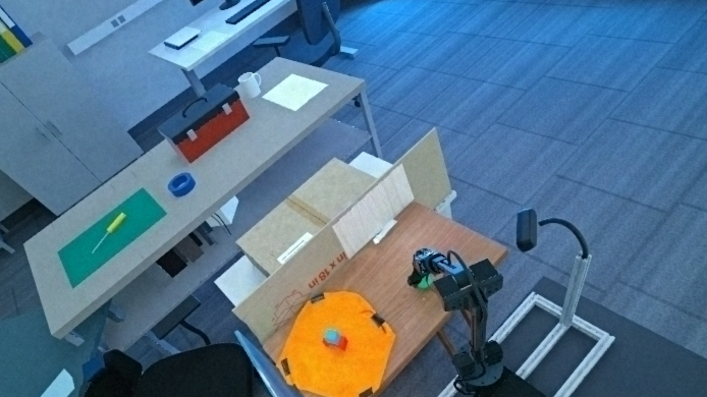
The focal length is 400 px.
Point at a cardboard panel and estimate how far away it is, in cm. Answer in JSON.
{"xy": [421, 175], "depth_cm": 128.8}
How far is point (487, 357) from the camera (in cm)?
83.0
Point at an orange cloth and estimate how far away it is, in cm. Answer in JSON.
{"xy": [332, 313], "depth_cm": 113.7}
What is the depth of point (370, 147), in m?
2.663
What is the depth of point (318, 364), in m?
1.053
